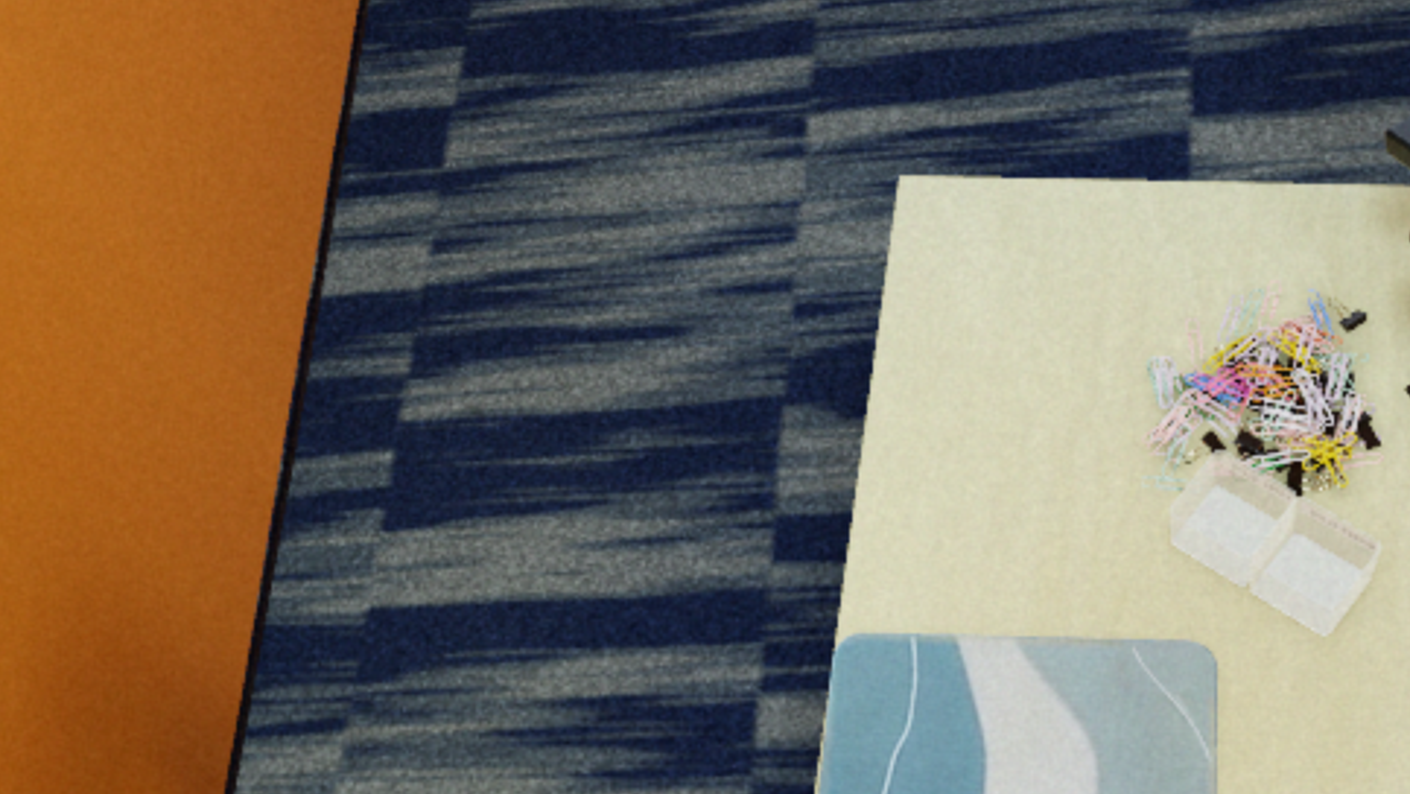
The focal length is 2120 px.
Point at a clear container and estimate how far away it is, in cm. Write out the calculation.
Pixel: (1265, 547)
Opposite edges: (1185, 488), (1359, 593)
Size in the image = √((1359 - 1185)² + (593 - 488)²) = 203 px
Actual size ≈ 15.4 cm
Depth = focal length × actual size / size in the image = 2120 × 15.4 / 203 = 160.8 cm
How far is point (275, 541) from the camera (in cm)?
269.0
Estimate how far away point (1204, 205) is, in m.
1.815
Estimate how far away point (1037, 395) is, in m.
1.761
